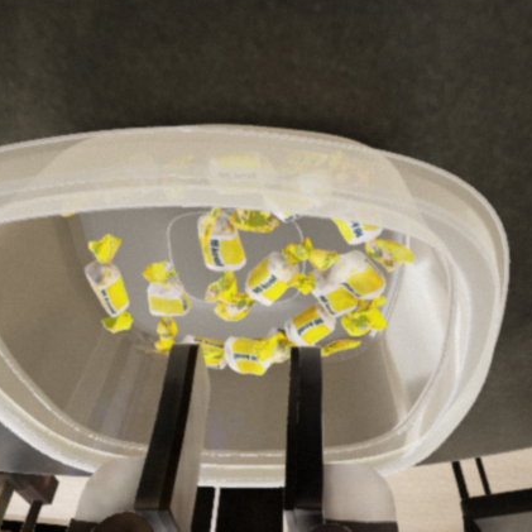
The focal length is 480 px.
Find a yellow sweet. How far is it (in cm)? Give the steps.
Location: (221, 231)
Endpoints: (204, 258), (244, 254)
Apparent size = sqrt((244 - 204)^2 + (258 - 254)^2) = 40 px
Real size ≈ 1.5 cm
Distance = focal length * real size / apparent size = 480 * 1.5 / 40 = 18.0 cm
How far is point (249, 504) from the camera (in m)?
0.564
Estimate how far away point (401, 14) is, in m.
0.137
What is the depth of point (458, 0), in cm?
13.4
